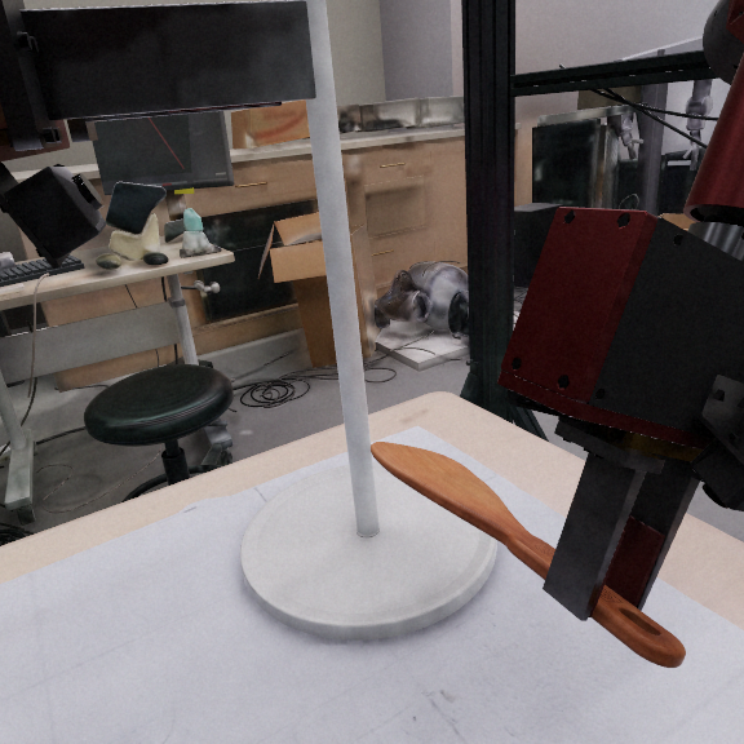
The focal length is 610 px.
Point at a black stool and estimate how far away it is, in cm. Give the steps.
Pixel: (140, 398)
Endpoints: (111, 444), (232, 401)
Size in the image = sqrt((232 - 111)^2 + (444 - 401)^2) = 128 px
Physical size ≈ 25.6 cm
Depth = focal length * physical size / size in the image = 610 * 25.6 / 128 = 122.0 cm
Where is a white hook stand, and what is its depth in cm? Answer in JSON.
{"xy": [339, 557], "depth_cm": 47.7}
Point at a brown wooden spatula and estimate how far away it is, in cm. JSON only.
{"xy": [472, 500], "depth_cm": 35.5}
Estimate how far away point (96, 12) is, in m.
0.153
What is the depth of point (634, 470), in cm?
25.1
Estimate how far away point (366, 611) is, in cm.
42.5
